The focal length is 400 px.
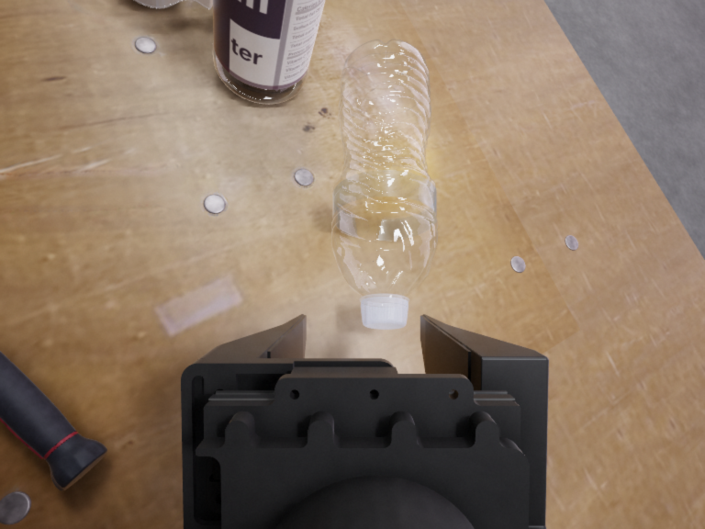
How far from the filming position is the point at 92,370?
0.688ft

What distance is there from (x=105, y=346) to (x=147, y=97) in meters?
0.162

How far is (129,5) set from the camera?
0.280m

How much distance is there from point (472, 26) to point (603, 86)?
1.659 meters

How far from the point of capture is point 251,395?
107mm

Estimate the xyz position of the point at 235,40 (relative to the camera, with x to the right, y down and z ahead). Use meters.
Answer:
(-0.070, -0.133, 0.236)

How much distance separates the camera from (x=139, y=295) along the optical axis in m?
0.227

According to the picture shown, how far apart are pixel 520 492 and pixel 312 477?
0.050 meters

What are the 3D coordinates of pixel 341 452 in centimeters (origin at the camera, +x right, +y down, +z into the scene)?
(-0.3, 4.5, 9.5)

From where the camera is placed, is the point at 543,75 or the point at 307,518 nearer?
the point at 307,518

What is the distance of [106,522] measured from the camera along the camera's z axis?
0.634ft

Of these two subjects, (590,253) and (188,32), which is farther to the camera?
(590,253)

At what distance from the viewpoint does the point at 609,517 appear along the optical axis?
0.273m

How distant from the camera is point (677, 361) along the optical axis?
13.11 inches

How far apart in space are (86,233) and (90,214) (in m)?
0.012

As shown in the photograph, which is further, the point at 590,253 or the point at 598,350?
the point at 590,253

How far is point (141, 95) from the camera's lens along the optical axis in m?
0.262

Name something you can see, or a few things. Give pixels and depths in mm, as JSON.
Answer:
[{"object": "clear bottle", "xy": [389, 174], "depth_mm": 225}]
